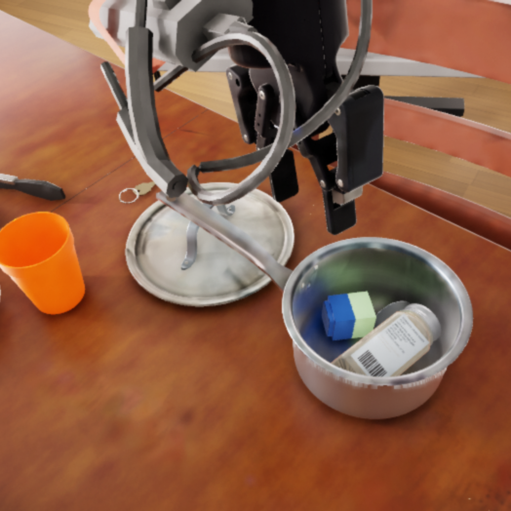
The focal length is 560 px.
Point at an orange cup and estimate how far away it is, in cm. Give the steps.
Location: (55, 263)
Opposite edges: (11, 221), (82, 297)
Apparent span = √((82 - 11)² + (297 - 221)²) = 104 px
Real span ≈ 10.9 cm
Depth = focal length · real span / apparent span = 560 · 10.9 / 104 = 58.7 cm
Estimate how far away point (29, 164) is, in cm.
79.3
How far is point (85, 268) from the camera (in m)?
0.649
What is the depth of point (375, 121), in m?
0.320
